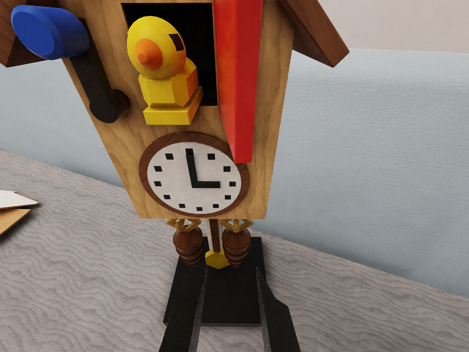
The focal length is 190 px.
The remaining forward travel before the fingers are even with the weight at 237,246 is 13 millimeters.
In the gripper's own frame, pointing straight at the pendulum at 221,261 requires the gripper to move down.
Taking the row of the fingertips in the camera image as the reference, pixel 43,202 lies above it.
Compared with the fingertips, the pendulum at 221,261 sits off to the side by 11 millimeters left.
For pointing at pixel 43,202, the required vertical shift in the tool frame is down.
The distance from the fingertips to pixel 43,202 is 403 millimeters.
